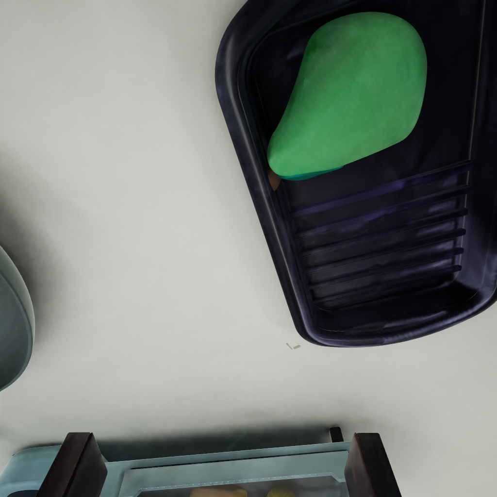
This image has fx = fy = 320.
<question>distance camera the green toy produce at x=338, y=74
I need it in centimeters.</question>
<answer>12.5</answer>
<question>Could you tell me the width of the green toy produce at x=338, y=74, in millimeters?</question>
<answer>56</answer>
